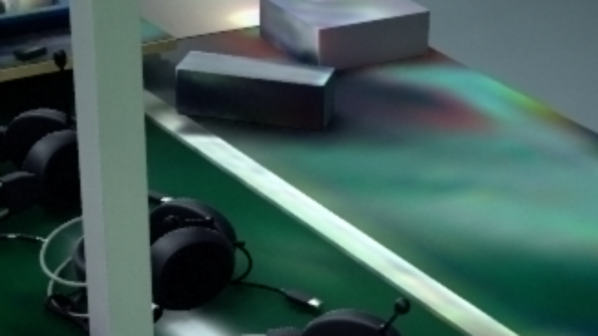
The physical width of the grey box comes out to 8 centimeters.
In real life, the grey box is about 19 centimeters long.
